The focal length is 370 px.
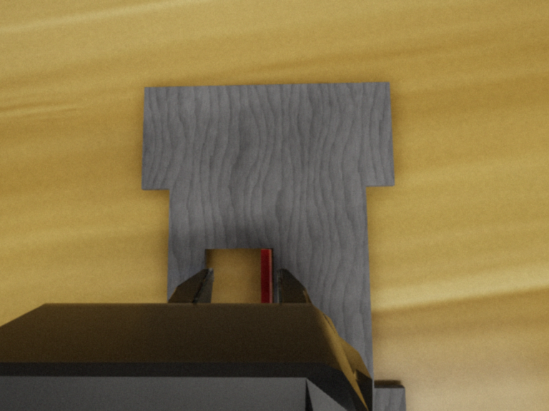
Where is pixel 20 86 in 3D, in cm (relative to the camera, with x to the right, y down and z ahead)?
(-12.8, -6.0, 18.9)

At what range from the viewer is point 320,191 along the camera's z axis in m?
0.17

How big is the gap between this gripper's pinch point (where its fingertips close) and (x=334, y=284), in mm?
48

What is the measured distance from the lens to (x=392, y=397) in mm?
163

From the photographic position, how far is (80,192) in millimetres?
182

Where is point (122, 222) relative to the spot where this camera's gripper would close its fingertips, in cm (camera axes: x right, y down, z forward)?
(-6.2, -1.7, 3.7)

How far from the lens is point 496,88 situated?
0.600 feet

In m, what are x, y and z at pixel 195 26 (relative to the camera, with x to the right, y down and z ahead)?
(-0.040, -0.091, 0.191)

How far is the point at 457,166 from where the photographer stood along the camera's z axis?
179mm

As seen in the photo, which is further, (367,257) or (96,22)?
(96,22)

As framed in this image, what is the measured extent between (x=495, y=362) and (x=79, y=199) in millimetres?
207

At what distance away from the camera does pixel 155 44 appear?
7.49 inches

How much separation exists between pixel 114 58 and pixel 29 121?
52 mm

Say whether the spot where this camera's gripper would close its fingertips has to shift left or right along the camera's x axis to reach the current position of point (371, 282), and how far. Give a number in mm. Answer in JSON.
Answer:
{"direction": "right", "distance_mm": 56}

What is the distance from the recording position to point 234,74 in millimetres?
187

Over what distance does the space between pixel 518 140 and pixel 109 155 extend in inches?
7.81

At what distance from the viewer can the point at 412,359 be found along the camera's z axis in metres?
0.17

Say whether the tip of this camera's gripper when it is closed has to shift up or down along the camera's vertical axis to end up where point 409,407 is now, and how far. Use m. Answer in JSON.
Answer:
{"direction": "down", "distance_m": 0.064}

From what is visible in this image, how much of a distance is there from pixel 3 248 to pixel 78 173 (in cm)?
5.0

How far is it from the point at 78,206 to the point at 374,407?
0.16 m

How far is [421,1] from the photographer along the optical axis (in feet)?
0.62

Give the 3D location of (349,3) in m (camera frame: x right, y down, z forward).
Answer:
(0.038, -0.103, 0.190)

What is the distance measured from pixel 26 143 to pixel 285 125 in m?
0.13
